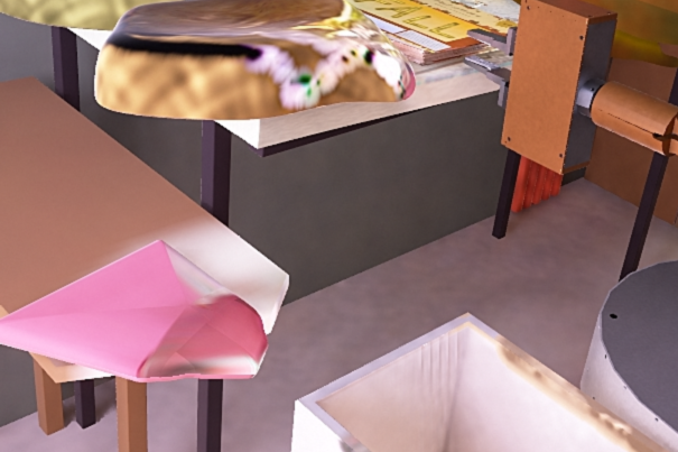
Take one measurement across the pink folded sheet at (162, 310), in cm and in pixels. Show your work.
True size: about 21.0 cm
Edge pixels: (4, 316), (253, 307)
Size in pixels = sqrt((253 - 4)^2 + (316 - 307)^2) = 249 px
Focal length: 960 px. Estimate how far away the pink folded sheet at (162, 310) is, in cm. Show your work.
Depth = focal length * true size / size in pixels = 960 * 21.0 / 249 = 81.0 cm
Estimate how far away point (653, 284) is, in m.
1.569
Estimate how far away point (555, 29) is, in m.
0.889
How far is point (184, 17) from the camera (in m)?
0.883
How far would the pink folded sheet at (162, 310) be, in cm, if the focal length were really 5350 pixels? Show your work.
Depth = focal length * true size / size in pixels = 5350 * 21.0 / 249 = 451.2 cm
